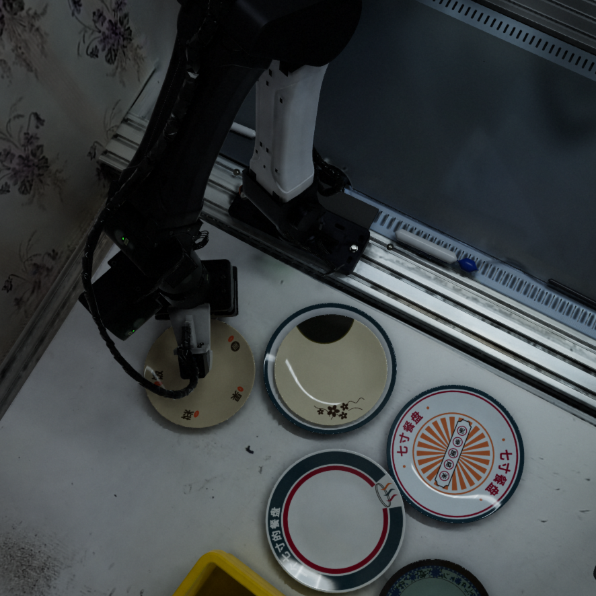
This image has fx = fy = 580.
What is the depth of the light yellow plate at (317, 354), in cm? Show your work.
Real span ~ 15.4 cm
Opposite edges: (274, 369), (387, 369)
Span in pixels = 387 - 274 = 113 px
Distance from the camera = focal length * real span / span in pixels = 580 * 15.4 / 113 = 79.0 cm
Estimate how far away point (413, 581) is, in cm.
75.5
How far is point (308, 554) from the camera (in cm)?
76.4
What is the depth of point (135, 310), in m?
0.627
